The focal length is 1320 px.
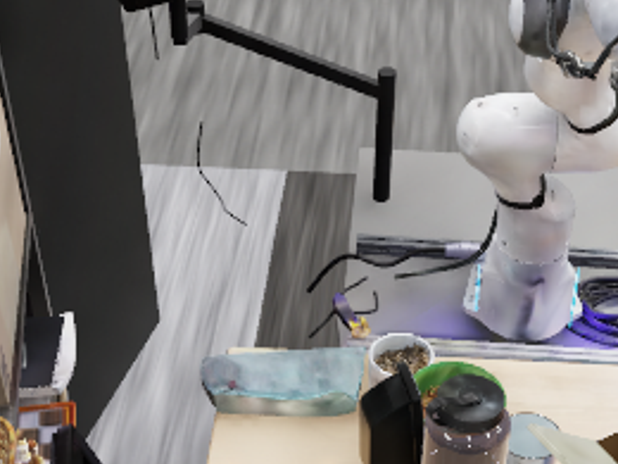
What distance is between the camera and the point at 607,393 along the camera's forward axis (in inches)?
64.82

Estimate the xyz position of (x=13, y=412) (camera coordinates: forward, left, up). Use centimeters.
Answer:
(197.4, 44.3, -27.1)

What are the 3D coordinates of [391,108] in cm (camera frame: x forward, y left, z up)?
(220.9, -13.7, 20.4)

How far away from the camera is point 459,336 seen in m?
2.052

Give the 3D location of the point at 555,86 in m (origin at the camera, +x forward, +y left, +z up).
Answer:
(1.695, -0.315, 0.184)

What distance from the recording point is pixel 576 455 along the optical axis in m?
1.284

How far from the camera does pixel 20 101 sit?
2.291 metres

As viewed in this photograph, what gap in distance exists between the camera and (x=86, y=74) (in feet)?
8.256

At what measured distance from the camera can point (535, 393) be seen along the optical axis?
1647 mm

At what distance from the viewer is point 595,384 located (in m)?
1.660

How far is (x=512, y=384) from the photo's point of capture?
1.661 meters

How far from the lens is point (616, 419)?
1610 millimetres
